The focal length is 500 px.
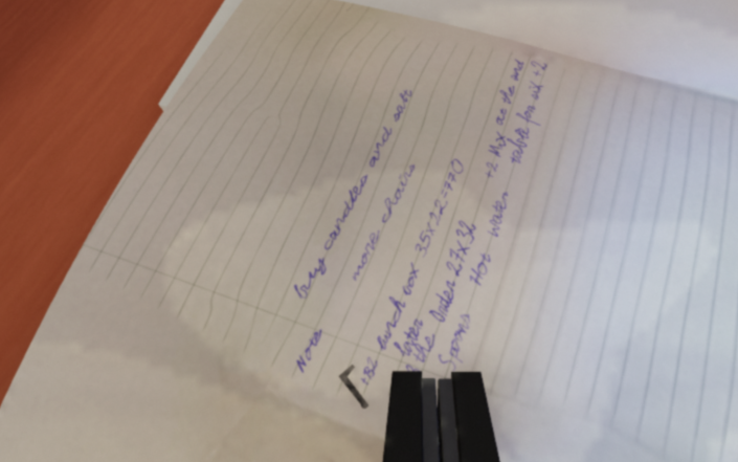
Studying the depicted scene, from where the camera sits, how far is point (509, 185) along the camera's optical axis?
168mm

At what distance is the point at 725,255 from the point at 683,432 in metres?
0.060

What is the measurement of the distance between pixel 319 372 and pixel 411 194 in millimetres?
65

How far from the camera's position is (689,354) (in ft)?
0.450

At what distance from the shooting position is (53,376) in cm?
15.9

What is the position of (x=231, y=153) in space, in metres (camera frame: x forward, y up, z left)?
(0.184, 0.027, 0.048)

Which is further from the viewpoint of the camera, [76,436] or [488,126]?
[488,126]

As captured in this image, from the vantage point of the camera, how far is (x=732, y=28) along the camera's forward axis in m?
0.201

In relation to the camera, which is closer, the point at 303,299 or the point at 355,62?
the point at 303,299

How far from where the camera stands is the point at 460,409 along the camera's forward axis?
10.0 centimetres

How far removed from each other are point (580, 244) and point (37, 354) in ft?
0.569

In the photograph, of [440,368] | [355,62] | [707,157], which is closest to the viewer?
[440,368]

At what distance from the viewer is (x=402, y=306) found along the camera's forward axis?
0.153 m

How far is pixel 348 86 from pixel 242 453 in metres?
0.132

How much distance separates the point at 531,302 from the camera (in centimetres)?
15.0

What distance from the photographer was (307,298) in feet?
0.515

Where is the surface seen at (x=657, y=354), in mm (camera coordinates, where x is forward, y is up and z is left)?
(139, -36, -85)

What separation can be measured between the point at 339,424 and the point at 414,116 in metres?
0.109

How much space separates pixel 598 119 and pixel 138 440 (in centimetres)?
18.5

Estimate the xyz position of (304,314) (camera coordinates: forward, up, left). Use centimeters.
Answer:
(15.5, -2.6, 2.0)

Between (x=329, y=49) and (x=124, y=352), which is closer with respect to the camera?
(x=124, y=352)

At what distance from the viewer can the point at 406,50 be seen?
0.668ft

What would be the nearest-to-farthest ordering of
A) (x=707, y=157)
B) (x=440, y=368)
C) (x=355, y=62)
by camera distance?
(x=440, y=368) → (x=707, y=157) → (x=355, y=62)
